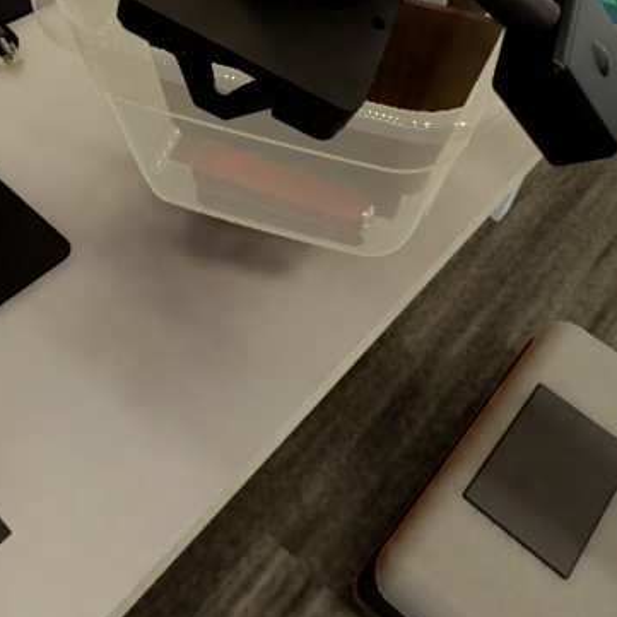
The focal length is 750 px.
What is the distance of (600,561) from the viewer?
0.92 meters

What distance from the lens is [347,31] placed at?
0.19 m

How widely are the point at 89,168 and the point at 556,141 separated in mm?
332

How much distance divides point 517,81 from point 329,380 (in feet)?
0.81

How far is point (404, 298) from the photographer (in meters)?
0.45

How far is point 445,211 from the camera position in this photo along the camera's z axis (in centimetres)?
47.9

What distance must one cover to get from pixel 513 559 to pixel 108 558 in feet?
2.21

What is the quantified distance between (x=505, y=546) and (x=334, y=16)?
2.780ft

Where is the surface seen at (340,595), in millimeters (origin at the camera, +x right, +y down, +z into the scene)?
(46, 384, 1075)

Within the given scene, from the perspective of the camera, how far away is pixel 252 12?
0.18 metres

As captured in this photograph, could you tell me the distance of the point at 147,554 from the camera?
14.31 inches

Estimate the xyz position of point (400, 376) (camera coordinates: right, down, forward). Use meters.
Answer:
(0.152, 0.108, 1.244)

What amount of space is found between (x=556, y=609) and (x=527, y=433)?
204mm

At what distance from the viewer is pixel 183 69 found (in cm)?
25.4

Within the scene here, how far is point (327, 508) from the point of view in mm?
1131

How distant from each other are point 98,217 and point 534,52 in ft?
1.04

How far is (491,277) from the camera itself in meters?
1.36

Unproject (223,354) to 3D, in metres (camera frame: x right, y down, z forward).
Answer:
(-0.046, 0.024, 0.415)
